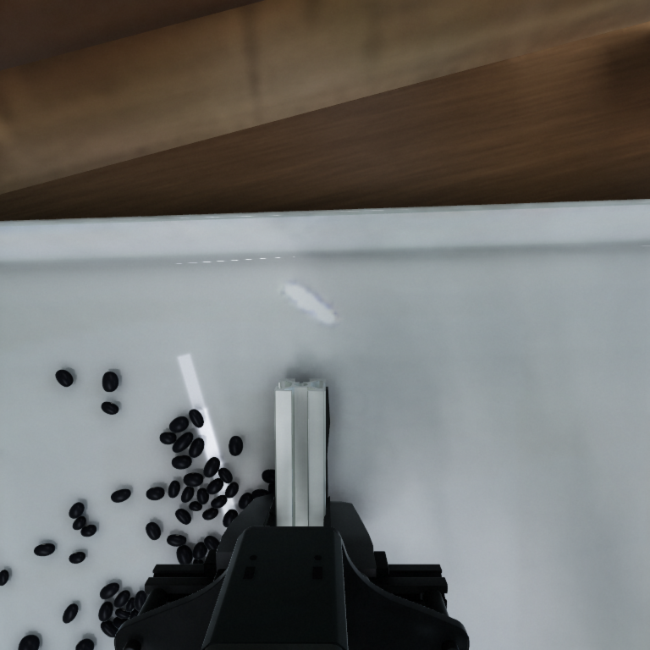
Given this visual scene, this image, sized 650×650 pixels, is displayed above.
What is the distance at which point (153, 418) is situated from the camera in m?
0.183

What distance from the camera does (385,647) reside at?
0.118 m

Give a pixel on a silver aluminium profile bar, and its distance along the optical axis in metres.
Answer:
[294,464], 0.165 metres

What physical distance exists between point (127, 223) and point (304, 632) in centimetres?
13.3

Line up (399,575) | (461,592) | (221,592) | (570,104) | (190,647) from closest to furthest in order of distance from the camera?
1. (221,592)
2. (190,647)
3. (399,575)
4. (570,104)
5. (461,592)

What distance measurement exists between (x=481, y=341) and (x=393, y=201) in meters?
0.072

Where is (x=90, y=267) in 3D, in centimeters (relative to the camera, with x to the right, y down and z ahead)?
(-10.1, -2.5, 17.6)

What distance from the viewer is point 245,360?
0.591 feet

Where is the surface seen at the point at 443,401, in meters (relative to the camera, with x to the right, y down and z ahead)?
(0.053, 0.034, 0.182)

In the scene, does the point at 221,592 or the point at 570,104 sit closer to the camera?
the point at 221,592

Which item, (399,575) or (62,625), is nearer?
(399,575)

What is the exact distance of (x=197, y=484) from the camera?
0.597 feet

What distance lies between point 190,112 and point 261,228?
0.191 ft

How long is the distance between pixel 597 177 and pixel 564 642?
0.703 ft

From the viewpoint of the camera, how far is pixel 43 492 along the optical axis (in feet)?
0.614

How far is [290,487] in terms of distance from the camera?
16.0cm

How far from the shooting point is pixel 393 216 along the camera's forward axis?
0.145m

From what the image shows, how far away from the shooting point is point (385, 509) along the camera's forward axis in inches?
7.37
